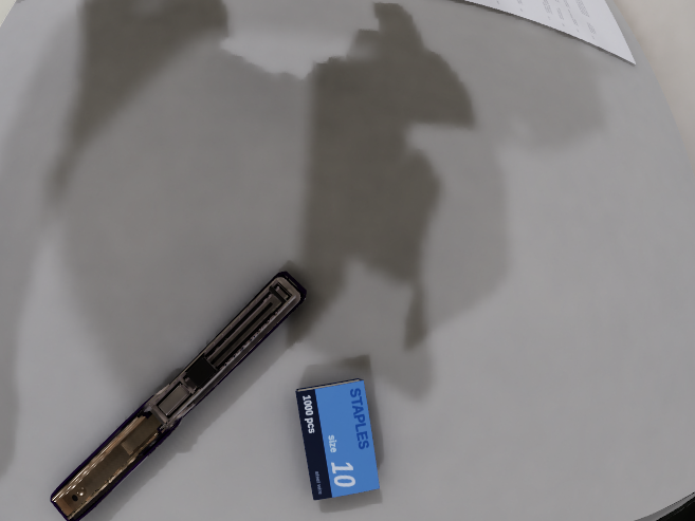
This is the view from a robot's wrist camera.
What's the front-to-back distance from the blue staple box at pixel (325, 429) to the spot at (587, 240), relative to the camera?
2.0 in
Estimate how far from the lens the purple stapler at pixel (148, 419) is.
5.7 in
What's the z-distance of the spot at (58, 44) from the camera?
7.7 in
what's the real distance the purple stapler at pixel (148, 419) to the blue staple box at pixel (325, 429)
3.1 in
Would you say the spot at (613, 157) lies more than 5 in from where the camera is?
yes
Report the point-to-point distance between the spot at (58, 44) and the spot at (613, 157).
16.0 in
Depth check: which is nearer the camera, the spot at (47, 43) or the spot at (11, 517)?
the spot at (11, 517)
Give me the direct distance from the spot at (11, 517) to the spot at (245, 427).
6.5 in
